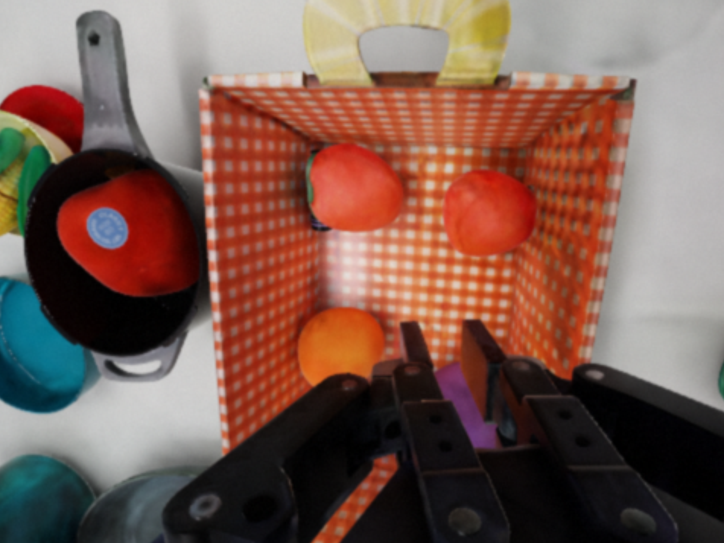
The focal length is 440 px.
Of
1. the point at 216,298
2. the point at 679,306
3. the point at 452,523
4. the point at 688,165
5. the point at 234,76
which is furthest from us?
the point at 679,306

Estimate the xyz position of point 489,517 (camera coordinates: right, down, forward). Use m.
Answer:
(0.020, 0.038, 0.067)

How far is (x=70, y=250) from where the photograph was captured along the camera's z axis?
10.06 inches

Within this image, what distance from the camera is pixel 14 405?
364 mm

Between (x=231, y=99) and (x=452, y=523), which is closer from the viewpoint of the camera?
(x=452, y=523)

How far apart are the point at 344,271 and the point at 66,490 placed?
321 millimetres

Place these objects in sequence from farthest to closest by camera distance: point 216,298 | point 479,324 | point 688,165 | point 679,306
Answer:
point 679,306 → point 688,165 → point 216,298 → point 479,324

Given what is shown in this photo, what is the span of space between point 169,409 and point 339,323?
19.4 cm

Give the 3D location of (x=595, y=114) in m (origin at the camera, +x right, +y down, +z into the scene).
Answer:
(0.096, -0.064, 0.179)

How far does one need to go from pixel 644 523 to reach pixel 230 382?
0.206 meters

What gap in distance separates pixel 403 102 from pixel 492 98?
38mm

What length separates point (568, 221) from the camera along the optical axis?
203 mm

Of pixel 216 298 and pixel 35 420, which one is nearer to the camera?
pixel 216 298

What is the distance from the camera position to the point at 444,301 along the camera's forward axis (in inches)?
11.52

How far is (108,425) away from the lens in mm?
390

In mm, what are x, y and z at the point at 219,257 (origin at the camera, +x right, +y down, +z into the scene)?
(-69, -7, 217)

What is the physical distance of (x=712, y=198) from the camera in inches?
10.02

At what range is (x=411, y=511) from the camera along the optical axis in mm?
79

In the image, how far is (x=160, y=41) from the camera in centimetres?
29.4

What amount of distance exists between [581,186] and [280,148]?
0.502 ft

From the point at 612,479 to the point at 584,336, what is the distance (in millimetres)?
129

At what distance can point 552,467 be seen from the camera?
8.5cm

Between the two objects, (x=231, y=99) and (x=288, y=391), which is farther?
(x=288, y=391)
